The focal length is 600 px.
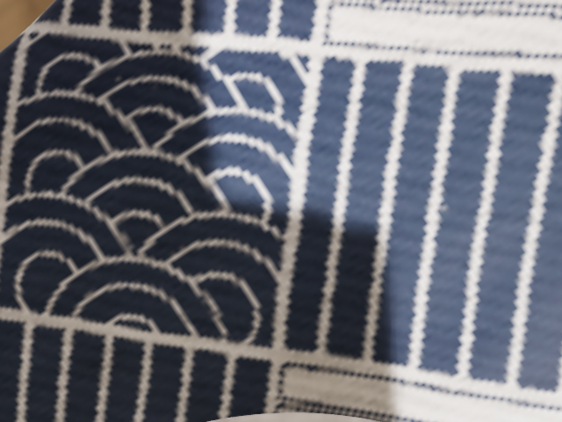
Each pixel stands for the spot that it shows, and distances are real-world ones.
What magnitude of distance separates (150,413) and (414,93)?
0.10m

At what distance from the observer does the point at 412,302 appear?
141mm

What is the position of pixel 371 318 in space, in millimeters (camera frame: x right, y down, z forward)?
(22, 26, 143)

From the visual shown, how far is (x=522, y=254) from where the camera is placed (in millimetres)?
136

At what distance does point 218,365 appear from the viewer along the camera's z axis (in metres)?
0.15

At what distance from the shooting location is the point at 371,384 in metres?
0.14

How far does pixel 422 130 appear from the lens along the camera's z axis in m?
0.14

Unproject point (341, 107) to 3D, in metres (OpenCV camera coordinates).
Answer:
(0.014, -0.025, 0.143)

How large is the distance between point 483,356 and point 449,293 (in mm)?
16

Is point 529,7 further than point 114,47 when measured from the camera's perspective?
No

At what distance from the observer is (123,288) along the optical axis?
0.493ft

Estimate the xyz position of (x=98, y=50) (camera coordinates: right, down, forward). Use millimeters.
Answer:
(-46, -41, 151)

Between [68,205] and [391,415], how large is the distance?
3.74 inches

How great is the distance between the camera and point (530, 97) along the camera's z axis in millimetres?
133

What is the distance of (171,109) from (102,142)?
1.9 centimetres

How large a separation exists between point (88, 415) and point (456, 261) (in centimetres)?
10.3

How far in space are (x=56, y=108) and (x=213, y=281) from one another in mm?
59

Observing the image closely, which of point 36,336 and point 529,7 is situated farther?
point 36,336

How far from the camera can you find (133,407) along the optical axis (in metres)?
0.15

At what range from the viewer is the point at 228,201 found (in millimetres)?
146
